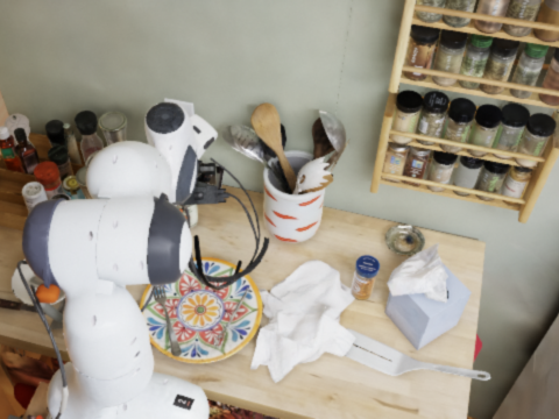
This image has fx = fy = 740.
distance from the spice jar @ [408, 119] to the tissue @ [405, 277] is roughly 1.1 ft
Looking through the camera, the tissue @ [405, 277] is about 5.0 ft away.
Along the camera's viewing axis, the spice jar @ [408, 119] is 4.7 ft out.
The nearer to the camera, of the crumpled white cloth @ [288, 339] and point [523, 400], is the crumpled white cloth @ [288, 339].
